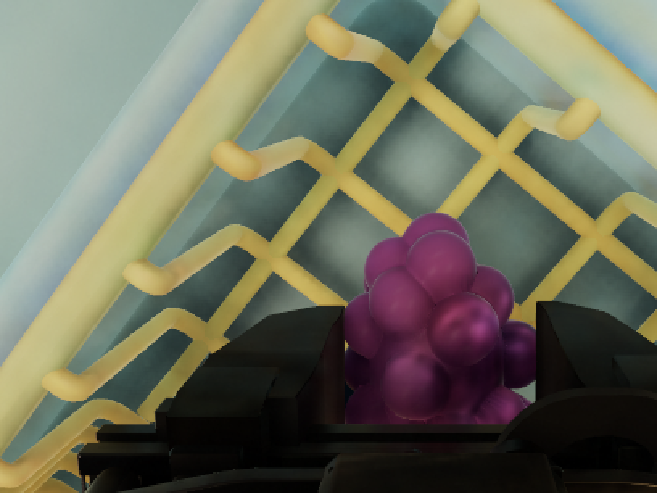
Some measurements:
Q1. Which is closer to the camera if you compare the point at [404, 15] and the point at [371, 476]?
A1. the point at [371, 476]

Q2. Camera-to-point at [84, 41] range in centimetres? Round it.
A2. 21 centimeters

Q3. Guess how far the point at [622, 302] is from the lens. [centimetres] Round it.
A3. 20 centimeters

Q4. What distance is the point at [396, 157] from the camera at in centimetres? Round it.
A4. 20 centimeters

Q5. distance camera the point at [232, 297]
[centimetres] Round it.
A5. 20 centimeters

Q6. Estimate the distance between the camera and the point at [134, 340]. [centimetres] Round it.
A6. 18 centimeters

